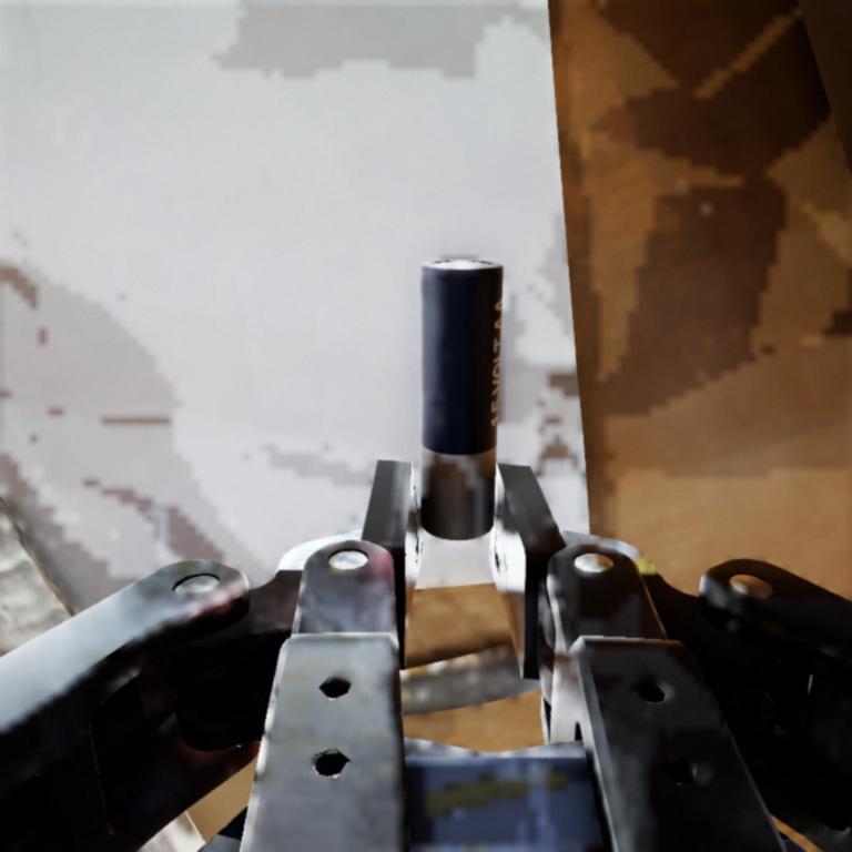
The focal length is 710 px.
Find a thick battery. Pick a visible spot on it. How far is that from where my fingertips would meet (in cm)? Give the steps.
Where the fingertips would meet: pixel (456, 509), depth ≈ 14.0 cm
Thick battery: pixel (454, 487), depth ≈ 12.6 cm
Ahead = object depth - fingertip depth = 12.6 - 14.0 = -1.4 cm
Right of the fingertips ≈ -0.1 cm
Down from the fingertips ≈ -0.6 cm
Total distance = √(ahead² + right² + down²) = √((-1.4)² + (-0.1)² + (-0.6)²) = 1.5 cm
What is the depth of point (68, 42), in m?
0.142
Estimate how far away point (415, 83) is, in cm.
14.2
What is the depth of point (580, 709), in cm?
6.7
